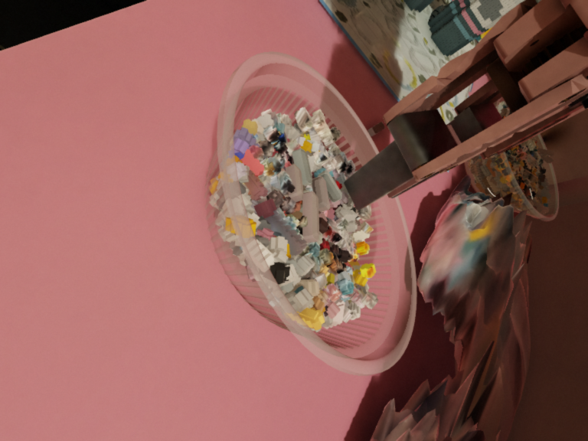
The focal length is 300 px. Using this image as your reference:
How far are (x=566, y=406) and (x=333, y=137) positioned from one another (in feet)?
0.952

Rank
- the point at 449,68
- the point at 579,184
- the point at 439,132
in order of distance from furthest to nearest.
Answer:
1. the point at 579,184
2. the point at 439,132
3. the point at 449,68

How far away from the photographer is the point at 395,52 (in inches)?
13.50

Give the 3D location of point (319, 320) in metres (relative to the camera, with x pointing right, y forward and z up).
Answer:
(0.011, 0.128, -0.043)

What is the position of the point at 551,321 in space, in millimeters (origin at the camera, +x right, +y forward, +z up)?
(257, 300, -101)

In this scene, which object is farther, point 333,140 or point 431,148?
point 333,140

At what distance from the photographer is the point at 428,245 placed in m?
0.254

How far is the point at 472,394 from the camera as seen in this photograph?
209 millimetres

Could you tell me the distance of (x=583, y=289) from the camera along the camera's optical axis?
0.303 metres

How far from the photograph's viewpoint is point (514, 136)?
141mm

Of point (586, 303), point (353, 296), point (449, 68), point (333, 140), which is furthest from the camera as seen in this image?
point (586, 303)

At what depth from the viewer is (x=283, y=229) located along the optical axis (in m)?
0.130

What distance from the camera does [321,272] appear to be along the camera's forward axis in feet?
0.487

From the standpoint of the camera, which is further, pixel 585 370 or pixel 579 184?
pixel 579 184

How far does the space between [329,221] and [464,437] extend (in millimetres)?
169

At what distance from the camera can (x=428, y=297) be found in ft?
0.765

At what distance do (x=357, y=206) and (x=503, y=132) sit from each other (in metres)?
0.096

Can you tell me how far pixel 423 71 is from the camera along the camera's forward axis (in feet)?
1.219

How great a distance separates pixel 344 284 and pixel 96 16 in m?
0.683

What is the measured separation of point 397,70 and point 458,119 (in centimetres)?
21.4

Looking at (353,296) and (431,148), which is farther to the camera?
(353,296)

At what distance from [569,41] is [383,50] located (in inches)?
10.73

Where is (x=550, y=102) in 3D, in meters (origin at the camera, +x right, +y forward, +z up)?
(0.075, 0.088, 0.035)
